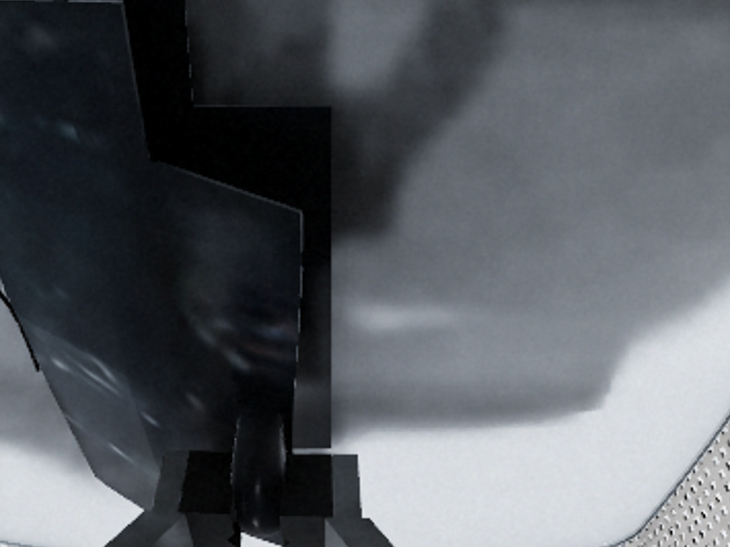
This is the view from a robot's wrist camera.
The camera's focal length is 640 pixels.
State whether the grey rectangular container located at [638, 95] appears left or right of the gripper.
right
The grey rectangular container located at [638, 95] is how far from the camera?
11.0 centimeters
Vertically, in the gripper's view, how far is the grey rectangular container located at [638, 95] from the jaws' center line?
up by 7.3 centimeters
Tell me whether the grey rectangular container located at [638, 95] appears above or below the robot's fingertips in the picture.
above
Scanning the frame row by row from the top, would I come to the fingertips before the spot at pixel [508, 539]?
yes
